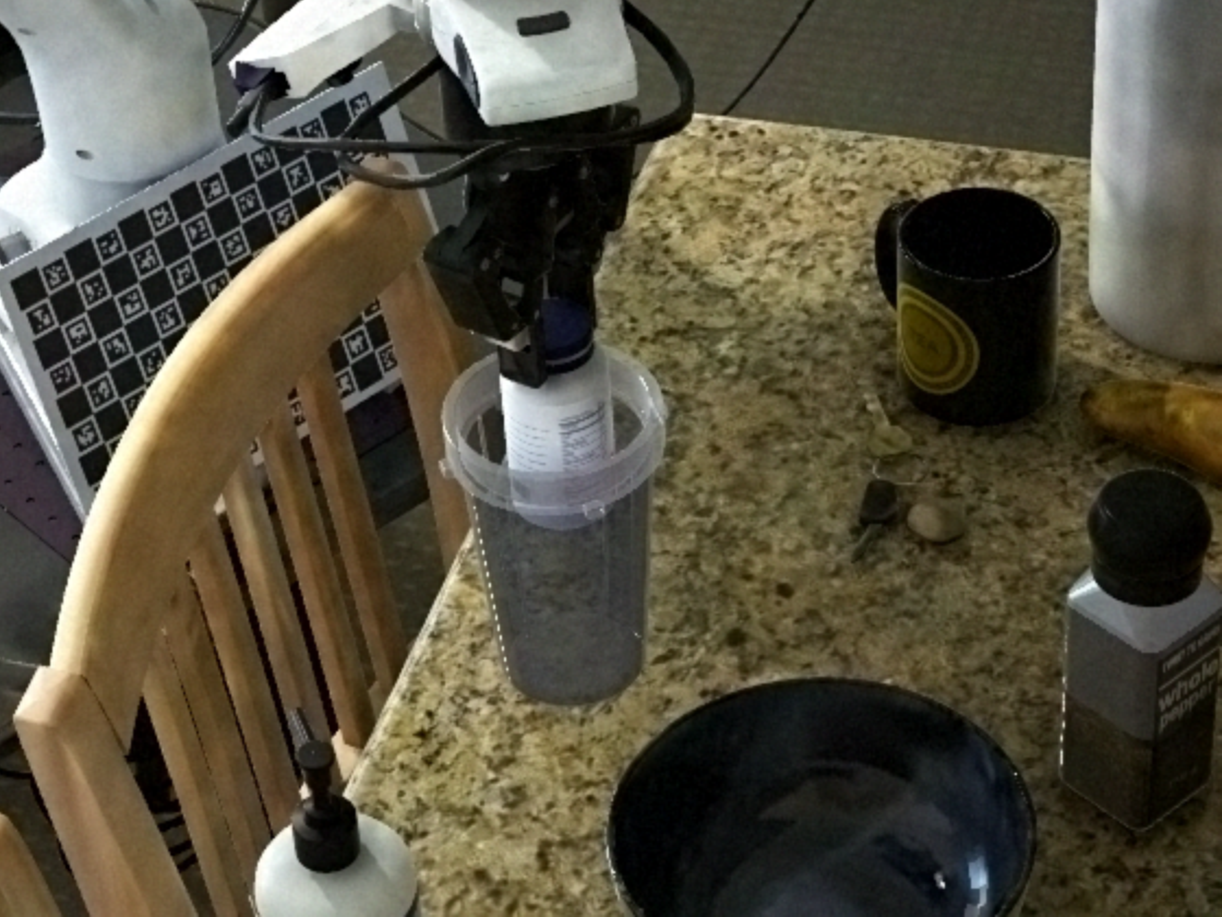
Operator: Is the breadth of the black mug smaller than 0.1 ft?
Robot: no
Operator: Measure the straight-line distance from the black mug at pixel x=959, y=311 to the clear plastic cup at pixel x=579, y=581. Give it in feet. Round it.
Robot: ~1 ft
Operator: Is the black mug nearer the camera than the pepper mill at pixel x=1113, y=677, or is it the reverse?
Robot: the pepper mill
